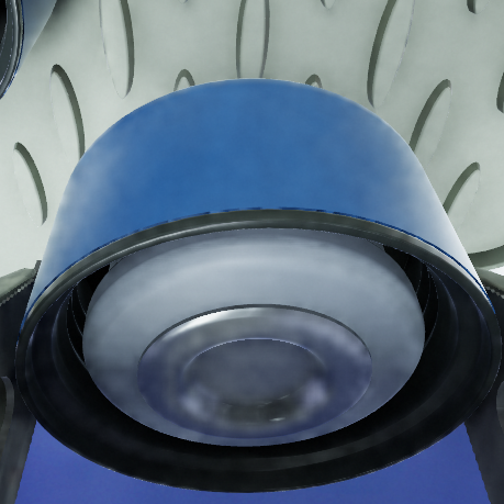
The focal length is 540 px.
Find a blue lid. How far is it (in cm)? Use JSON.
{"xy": [236, 237], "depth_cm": 6.3}
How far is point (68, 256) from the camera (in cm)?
6.1
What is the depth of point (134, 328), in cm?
6.9
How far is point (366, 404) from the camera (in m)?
0.082
